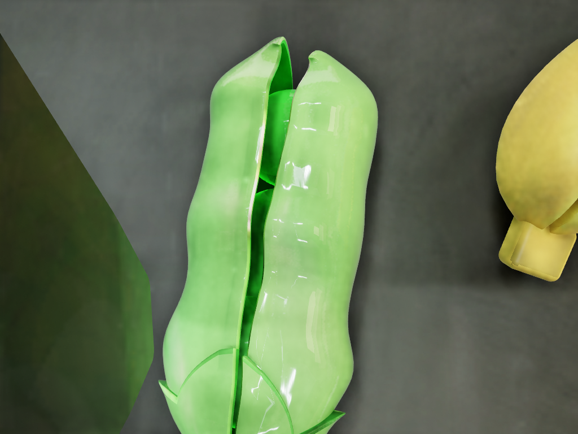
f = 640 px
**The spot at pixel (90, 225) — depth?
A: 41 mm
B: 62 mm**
B

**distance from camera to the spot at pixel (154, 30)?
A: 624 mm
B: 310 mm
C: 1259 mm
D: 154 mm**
D

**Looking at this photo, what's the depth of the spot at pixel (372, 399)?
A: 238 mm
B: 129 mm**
B

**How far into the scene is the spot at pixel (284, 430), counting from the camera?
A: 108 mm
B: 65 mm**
A

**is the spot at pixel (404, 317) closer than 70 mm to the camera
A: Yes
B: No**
B

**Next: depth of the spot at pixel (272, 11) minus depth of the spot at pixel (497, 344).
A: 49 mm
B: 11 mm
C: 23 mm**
C

